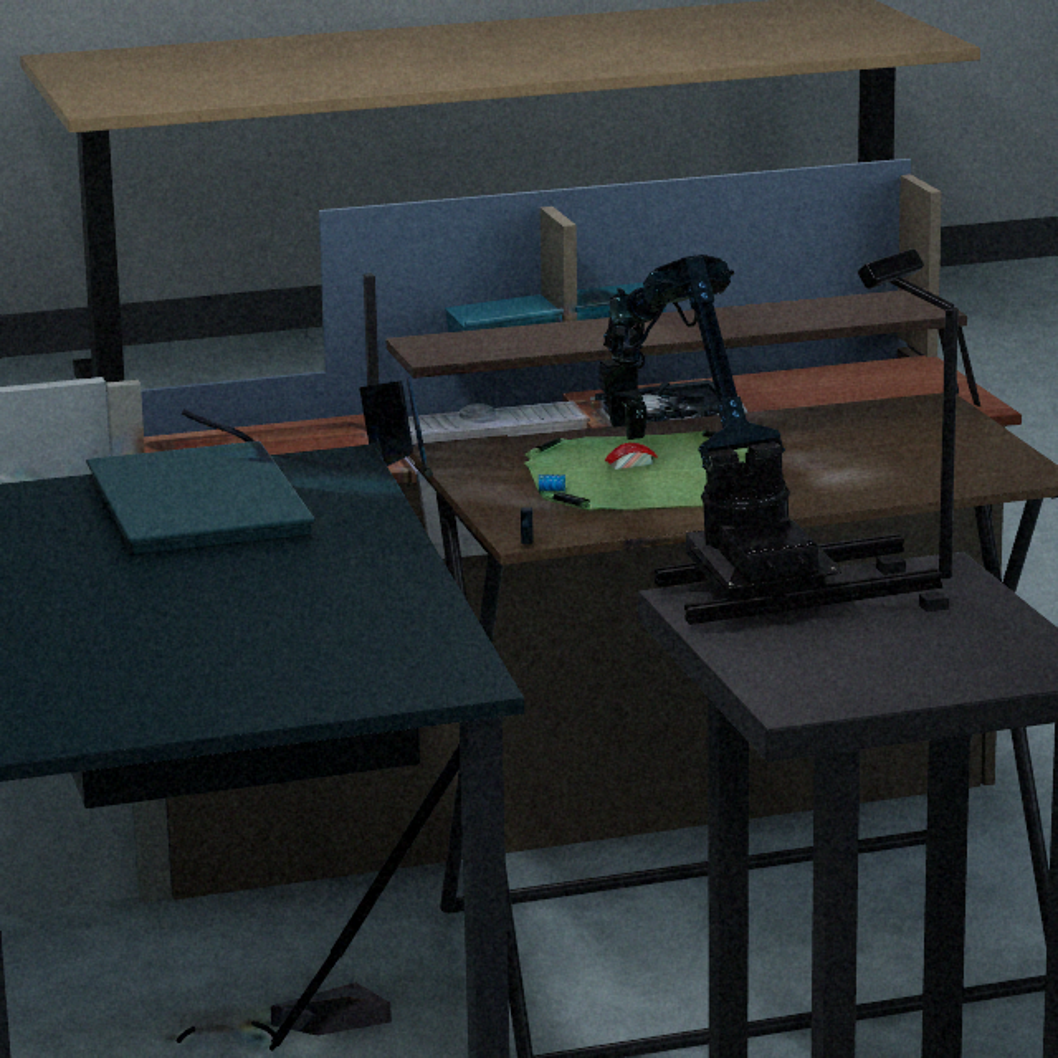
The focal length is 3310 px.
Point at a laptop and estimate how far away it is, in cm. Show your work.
Position in the image: (230, 493)
Edges: (108, 507), (292, 487)
Span in the image = sqrt((292 - 108)^2 + (507 - 487)^2) = 185 px
True span: about 24.3 cm
Distance = focal length * true span / span in the image = 3310 * 24.3 / 185 = 434.8 cm
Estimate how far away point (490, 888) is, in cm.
379.7
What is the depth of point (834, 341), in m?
5.413
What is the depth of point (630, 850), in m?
5.092
